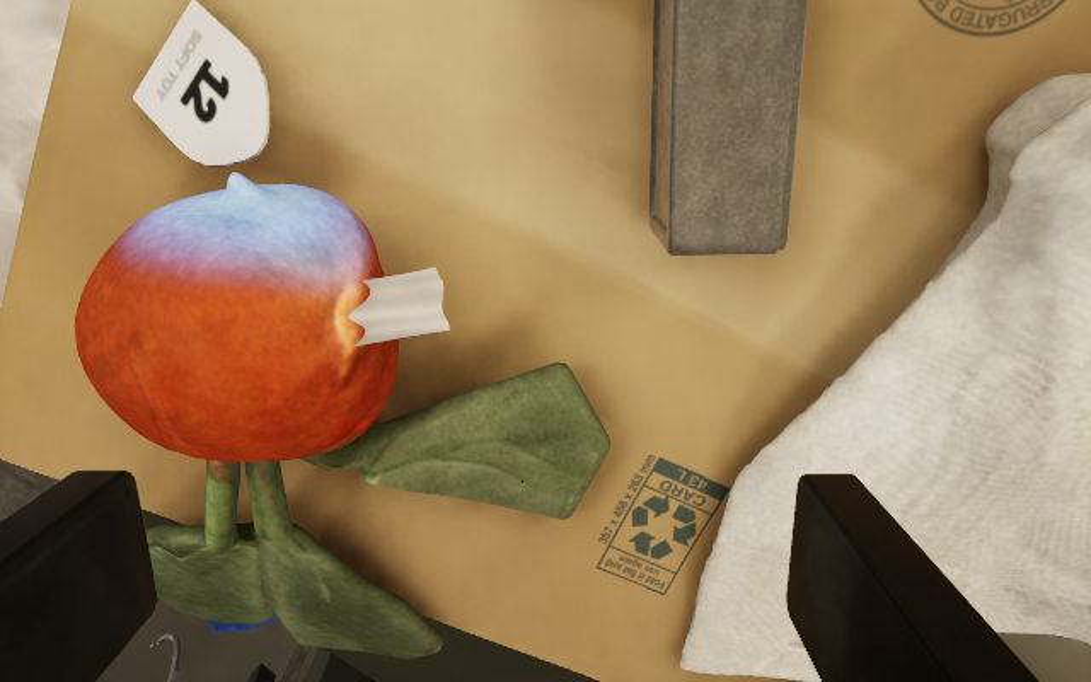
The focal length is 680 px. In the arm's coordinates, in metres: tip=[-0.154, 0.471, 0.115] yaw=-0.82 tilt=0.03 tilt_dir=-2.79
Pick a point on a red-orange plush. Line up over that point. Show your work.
Red-orange plush: at (294, 316)
Going straight down, the gripper lands at: (518, 292)
Error right in the picture ≈ -0.048 m
Error up in the picture ≈ 0.010 m, ignoring height (the point only appears below the landing spot because of the viewpoint)
Picture right, in the arm's axes = (cos(yaw), sin(yaw)) = (cos(-0.82), sin(-0.82)) = (0.682, -0.731)
Picture up, in the arm's axes = (-sin(yaw), cos(yaw)) = (0.731, 0.682)
Move = error right × picture right + error up × picture up = -0.048 × (0.682, -0.731) + 0.010 × (0.731, 0.682) = (-0.025, 0.042) m
New position = tip + move = (-0.154, 0.471) + (-0.025, 0.042) = (-0.179, 0.513) m
Length of the move = √((-0.025)² + 0.042²) = 0.049 m
Already lined up (within 0.02 m)? 0.049 ≥ 0.02, so no
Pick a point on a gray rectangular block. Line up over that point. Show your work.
Gray rectangular block: at (727, 183)
Going straight down, the gripper lands at: (518, 292)
Error right in the picture ≈ 0.052 m
Error up in the picture ≈ 0.039 m
Picture right, in the arm's axes = (cos(yaw), sin(yaw)) = (cos(-0.82), sin(-0.82)) = (0.682, -0.731)
Picture up, in the arm's axes = (-sin(yaw), cos(yaw)) = (0.731, 0.682)
Move = error right × picture right + error up × picture up = 0.052 × (0.682, -0.731) + 0.039 × (0.731, 0.682) = (0.064, -0.011) m
New position = tip + move = (-0.154, 0.471) + (0.064, -0.011) = (-0.090, 0.460) m
Length of the move = √(0.064² + (-0.011)²) = 0.065 m
Already lined up (within 0.02 m)? 0.065 ≥ 0.02, so no
